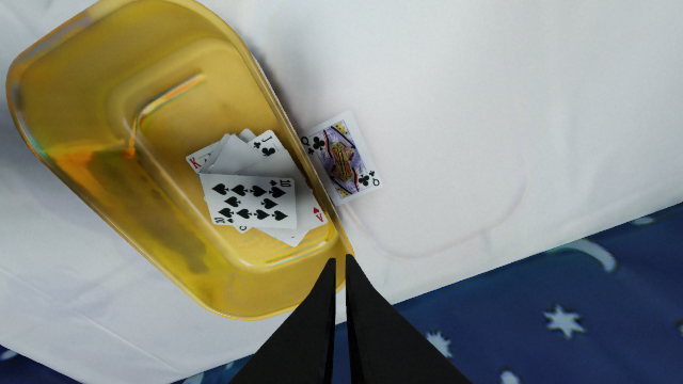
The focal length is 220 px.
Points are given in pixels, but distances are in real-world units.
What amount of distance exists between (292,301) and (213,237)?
4.53 inches

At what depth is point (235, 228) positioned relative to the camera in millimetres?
252

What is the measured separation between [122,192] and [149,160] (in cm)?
3.9

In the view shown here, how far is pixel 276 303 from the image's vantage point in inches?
9.28

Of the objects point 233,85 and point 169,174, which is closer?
point 233,85

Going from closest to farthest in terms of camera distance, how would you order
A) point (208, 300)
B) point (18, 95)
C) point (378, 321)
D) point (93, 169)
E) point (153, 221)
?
point (378, 321) < point (18, 95) < point (93, 169) < point (153, 221) < point (208, 300)

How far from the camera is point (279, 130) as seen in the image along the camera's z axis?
205 mm

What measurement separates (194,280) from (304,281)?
108 millimetres

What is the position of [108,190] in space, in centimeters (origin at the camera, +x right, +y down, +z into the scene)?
(-18.8, -0.1, 17.8)

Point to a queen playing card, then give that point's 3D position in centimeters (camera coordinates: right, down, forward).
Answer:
(343,170), at (0.2, -2.2, 22.6)

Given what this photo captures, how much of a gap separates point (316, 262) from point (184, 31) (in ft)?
0.76

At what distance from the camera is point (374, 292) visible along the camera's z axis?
2.71 inches

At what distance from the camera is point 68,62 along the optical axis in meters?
0.14

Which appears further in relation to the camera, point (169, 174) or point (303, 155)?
point (169, 174)

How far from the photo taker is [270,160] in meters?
0.20

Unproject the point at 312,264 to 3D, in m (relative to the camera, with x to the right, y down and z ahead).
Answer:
(-0.034, 0.083, 0.256)

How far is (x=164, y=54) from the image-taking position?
0.17m

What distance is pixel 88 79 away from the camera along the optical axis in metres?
0.16
